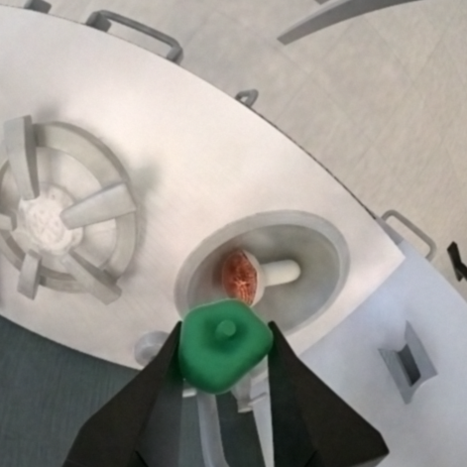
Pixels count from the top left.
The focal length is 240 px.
Tell me whether the tap handle near (242, 393) is left or right of the end effector. Format: JSON
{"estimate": "right"}
How far do you have to raise or lower the gripper, in its own frame, to point straight at the tap handle near (242, 393), in mm? Format: JSON Positive means down.
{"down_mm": 153}
